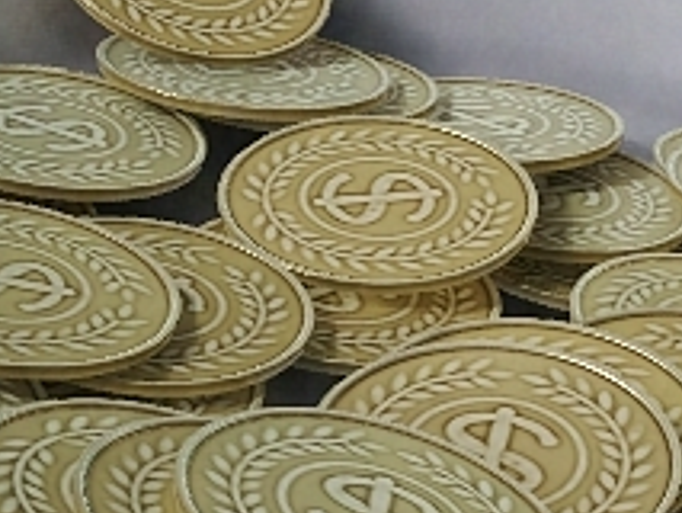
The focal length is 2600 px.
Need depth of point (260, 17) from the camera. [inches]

About 12 in

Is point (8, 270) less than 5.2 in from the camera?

No

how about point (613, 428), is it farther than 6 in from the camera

Yes

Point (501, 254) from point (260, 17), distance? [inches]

About 2 in

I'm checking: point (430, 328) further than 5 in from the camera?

Yes

